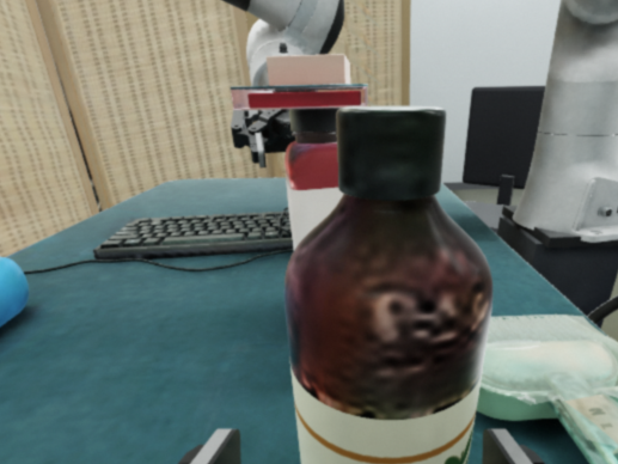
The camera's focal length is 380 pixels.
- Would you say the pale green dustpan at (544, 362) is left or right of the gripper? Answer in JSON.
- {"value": "right"}
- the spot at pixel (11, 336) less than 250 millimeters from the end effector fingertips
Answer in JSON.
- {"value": false}
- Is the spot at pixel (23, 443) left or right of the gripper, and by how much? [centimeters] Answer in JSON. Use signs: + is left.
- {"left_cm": 21.7}
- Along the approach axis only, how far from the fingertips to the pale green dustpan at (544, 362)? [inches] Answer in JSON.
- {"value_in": 4.6}
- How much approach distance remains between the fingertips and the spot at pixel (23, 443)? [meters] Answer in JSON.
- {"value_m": 0.100}
